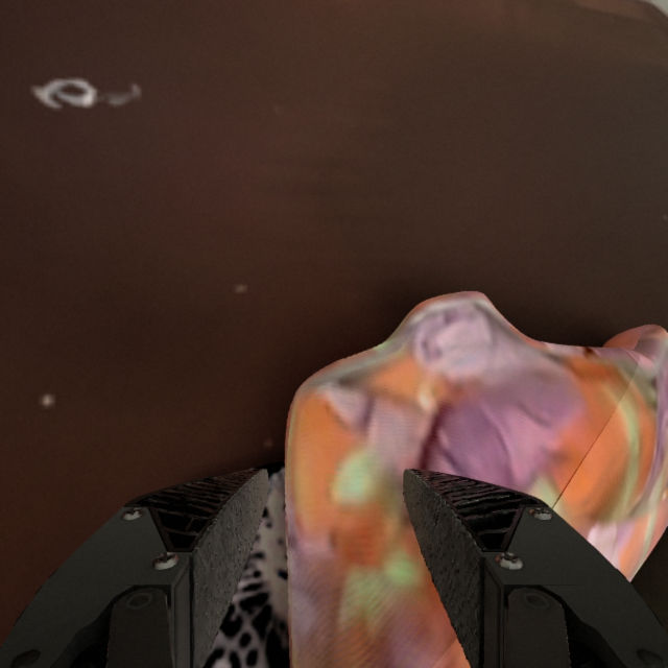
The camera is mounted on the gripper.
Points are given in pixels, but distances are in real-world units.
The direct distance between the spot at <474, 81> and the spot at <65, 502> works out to 38.5 cm.
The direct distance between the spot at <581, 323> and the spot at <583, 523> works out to 17.3 cm.
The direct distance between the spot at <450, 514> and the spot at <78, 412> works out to 18.5 cm.
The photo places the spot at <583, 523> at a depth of 16.4 cm.
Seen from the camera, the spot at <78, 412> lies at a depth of 19.5 cm.
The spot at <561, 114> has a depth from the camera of 32.5 cm.
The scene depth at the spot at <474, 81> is 30.6 cm.
